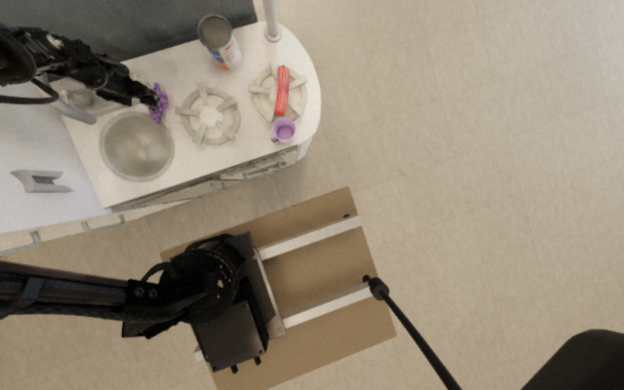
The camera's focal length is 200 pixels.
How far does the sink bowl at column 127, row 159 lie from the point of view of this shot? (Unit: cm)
50.5

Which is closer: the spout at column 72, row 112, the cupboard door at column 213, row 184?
spout

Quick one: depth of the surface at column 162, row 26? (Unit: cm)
47.2

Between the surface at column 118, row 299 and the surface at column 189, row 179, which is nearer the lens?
surface at column 118, row 299

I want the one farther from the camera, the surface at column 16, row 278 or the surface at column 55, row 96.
surface at column 55, row 96

